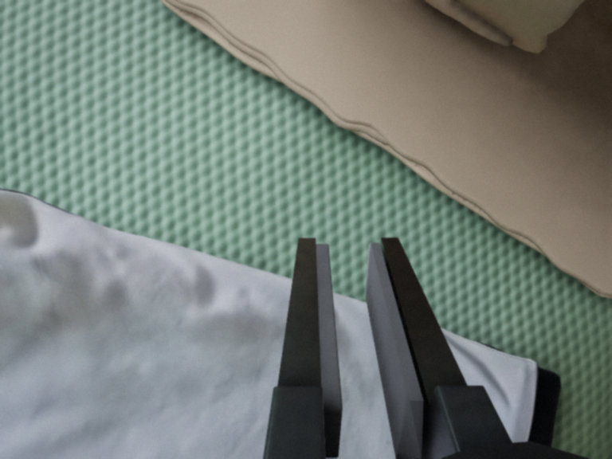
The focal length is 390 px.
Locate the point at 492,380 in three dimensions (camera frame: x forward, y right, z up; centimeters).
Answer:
(16.7, 7.9, -6.4)

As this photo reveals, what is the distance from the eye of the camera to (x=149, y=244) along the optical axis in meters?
0.14

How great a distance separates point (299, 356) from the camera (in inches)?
2.49

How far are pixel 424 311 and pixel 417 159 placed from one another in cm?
12.6

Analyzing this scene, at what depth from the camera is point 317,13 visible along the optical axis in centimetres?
17.9

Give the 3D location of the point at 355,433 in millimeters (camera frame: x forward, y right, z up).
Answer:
(154, 19, -80)

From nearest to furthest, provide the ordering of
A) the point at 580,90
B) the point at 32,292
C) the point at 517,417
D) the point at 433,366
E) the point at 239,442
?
the point at 433,366 → the point at 32,292 → the point at 239,442 → the point at 517,417 → the point at 580,90

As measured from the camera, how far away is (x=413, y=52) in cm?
18.3

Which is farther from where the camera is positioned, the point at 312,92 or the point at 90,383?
the point at 312,92

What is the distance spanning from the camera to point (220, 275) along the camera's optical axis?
140mm

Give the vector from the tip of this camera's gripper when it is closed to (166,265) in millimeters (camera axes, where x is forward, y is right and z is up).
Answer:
(35, -56, -3)

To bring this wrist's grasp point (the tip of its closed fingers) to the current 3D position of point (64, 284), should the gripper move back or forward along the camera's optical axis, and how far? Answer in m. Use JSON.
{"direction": "forward", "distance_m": 0.020}

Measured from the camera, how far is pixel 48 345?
0.410 ft

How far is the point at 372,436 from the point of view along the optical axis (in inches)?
6.13

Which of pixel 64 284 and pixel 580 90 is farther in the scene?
pixel 580 90

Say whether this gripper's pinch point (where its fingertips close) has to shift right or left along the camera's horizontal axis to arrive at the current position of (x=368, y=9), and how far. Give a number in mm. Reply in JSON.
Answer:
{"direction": "right", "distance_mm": 19}

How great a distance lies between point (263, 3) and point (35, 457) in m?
0.19

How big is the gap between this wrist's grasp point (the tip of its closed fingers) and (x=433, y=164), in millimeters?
109

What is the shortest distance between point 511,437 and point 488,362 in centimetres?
3.2

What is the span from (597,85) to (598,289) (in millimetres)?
99

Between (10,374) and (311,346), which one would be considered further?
(10,374)

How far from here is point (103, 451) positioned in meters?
0.13

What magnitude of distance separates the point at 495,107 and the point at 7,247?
201 millimetres

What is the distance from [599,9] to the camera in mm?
187

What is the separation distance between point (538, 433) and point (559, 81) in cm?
16.4

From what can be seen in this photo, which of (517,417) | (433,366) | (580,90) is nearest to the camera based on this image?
(433,366)

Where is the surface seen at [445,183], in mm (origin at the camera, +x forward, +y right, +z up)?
(185, 66, 22)
